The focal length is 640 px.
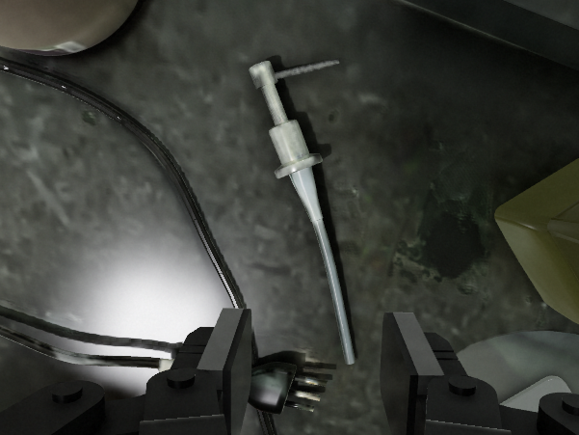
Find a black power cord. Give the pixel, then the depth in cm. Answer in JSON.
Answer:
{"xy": [204, 238], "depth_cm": 37.5}

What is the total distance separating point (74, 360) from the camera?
36.9 cm

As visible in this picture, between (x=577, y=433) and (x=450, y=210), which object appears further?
(x=450, y=210)

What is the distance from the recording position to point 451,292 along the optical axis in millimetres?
375

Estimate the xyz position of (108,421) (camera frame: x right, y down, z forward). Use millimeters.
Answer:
(-31, 35, 110)

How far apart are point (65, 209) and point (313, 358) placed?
172 mm

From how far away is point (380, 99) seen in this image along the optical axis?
0.367 metres

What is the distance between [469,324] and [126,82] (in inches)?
9.68

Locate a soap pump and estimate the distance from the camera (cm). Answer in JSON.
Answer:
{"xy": [293, 164], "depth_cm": 34.7}

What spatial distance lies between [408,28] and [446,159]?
77 mm

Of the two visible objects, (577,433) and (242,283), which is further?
(242,283)

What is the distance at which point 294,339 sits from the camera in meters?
0.383

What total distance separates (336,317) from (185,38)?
18.3cm

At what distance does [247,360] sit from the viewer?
150 mm

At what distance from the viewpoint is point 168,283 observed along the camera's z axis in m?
0.385

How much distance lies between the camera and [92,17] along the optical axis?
328 mm

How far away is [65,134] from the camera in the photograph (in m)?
0.380

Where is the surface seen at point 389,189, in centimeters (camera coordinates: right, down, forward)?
(5.8, -1.6, 37.1)

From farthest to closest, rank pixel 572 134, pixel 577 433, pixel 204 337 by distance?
pixel 572 134 → pixel 204 337 → pixel 577 433
